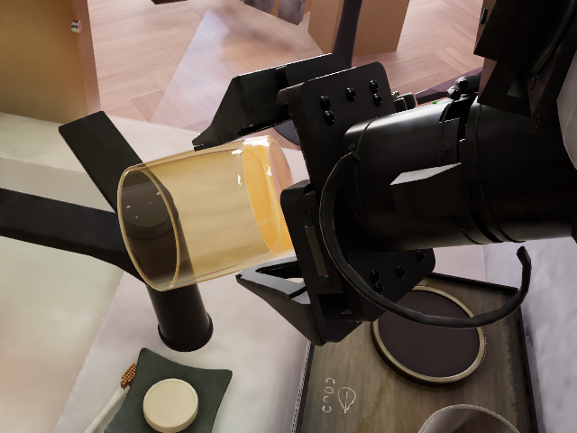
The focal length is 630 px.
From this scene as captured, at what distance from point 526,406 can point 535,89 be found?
38.6 cm

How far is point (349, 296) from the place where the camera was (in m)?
0.26

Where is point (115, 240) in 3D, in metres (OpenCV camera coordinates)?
(-0.138, 0.019, 0.503)

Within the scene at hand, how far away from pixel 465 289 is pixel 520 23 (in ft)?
1.39

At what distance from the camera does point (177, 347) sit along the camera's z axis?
1.878ft

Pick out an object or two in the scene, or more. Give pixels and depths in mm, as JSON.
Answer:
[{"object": "amber glass", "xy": [178, 202], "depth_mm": 309}, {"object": "white toothbrush", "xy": [126, 374], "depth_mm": 538}, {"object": "black faucet lever", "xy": [105, 157], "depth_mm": 494}, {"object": "round soap bar", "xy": [179, 398], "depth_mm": 521}]

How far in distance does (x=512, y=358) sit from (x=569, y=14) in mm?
418

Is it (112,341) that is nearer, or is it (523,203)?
(523,203)

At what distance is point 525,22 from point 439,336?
1.270 feet

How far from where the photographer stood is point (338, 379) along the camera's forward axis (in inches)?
18.64

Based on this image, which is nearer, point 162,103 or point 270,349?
point 270,349

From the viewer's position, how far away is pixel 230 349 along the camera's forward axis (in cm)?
58.2

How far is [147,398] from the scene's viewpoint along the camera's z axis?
0.52 m

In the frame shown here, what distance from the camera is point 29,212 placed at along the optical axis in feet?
1.66

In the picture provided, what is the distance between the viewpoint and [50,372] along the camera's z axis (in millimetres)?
684

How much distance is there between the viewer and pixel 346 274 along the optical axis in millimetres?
228

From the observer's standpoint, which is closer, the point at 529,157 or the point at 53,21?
the point at 529,157

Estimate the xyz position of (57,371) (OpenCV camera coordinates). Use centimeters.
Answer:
(-25.2, 16.9, 68.4)
